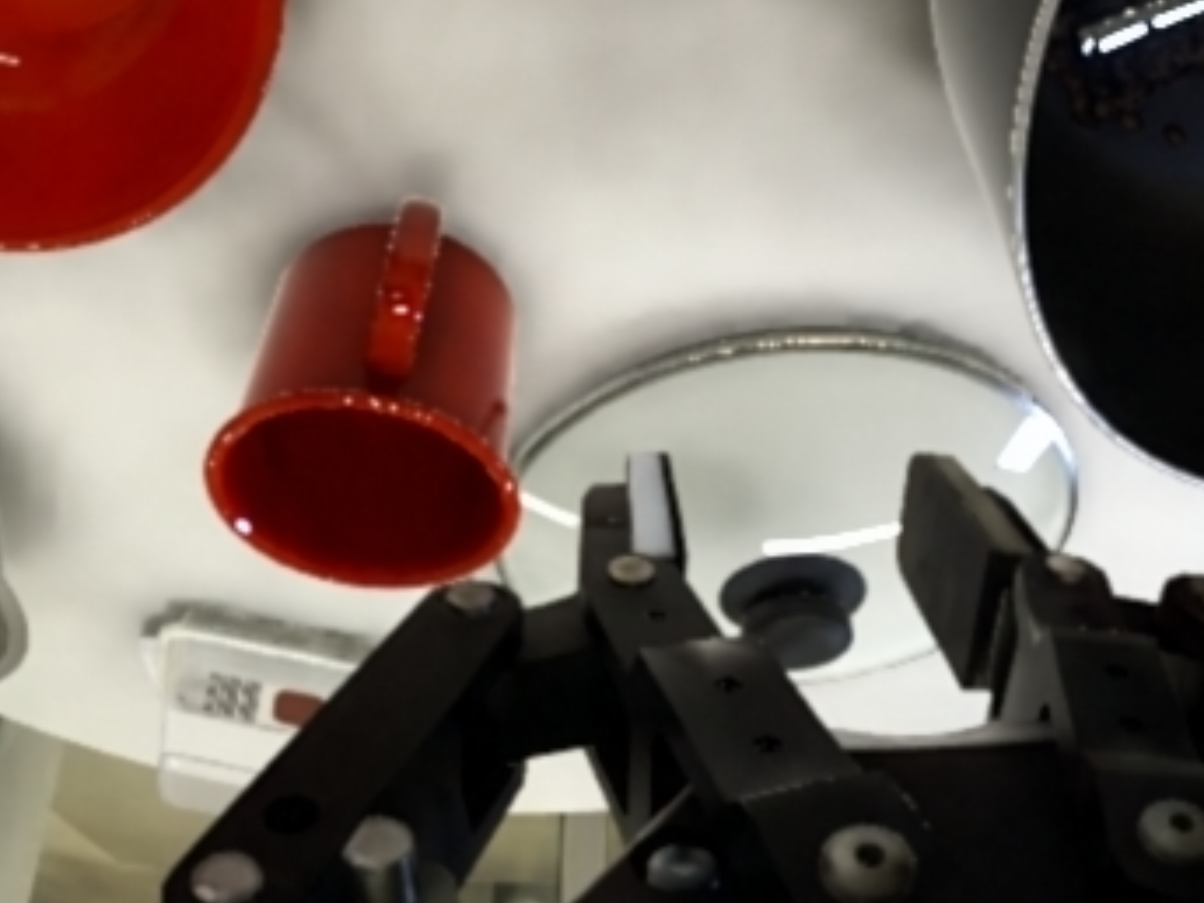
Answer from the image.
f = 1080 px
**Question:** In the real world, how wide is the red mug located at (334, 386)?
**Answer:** 7.8 cm

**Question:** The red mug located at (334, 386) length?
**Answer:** 11.3 cm

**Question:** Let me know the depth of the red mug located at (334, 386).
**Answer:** 27.3 cm

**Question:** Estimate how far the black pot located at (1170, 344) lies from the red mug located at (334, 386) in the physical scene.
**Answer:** 23.3 cm

